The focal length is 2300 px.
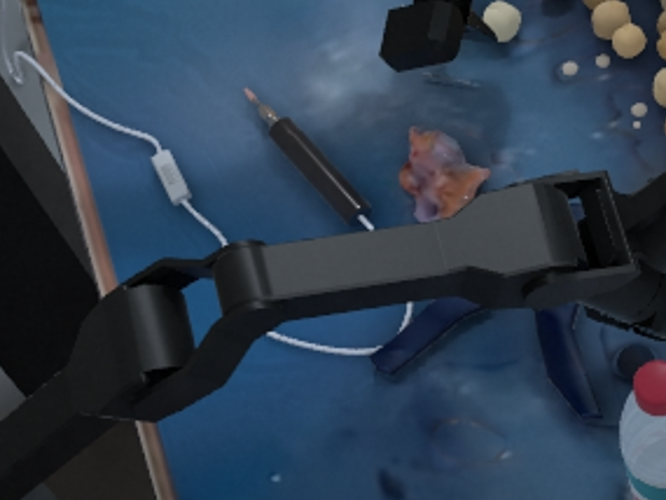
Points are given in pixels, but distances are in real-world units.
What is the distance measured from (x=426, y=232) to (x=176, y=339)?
169mm

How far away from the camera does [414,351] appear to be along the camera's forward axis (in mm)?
1705

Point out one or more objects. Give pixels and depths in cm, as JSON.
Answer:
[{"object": "jagged orange pink scrap", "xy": [438, 164], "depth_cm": 176.6}]

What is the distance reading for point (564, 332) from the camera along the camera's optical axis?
5.533 ft

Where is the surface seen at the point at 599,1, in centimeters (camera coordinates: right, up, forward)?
(20.9, 19.5, 179.3)

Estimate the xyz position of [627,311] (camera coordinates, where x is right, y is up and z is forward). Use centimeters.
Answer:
(19.3, -4.1, 149.9)

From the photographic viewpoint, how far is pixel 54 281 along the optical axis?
2.374 m

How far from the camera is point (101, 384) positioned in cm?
144.8

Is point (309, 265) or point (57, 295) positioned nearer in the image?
point (309, 265)

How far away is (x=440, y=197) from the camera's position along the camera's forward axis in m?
1.759

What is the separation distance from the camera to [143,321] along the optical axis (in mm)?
1436

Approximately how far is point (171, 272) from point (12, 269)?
2.958 feet

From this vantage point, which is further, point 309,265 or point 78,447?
point 78,447

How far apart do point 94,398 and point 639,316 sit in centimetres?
35.8

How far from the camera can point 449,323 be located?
1709 mm

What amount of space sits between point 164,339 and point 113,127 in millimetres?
448

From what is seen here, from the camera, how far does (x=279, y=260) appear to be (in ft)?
4.625
